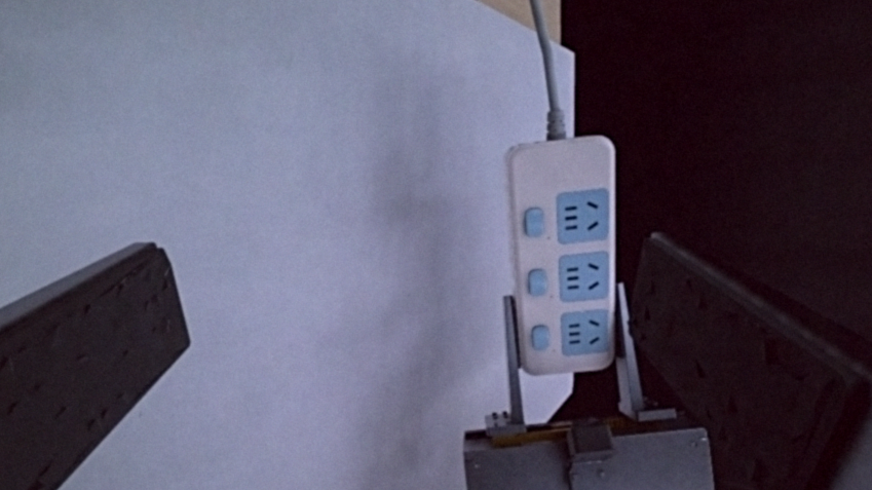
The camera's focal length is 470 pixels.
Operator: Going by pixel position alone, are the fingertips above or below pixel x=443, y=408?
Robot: Above
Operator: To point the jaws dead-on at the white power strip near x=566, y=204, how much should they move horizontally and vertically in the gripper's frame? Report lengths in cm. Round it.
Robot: Right by 9 cm, down by 3 cm
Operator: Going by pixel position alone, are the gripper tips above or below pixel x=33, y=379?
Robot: Above
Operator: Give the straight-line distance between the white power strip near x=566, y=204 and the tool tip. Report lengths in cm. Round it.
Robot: About 23 cm
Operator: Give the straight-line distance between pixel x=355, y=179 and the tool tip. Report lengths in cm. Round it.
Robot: About 24 cm
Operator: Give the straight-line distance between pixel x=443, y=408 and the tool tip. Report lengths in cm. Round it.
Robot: About 35 cm
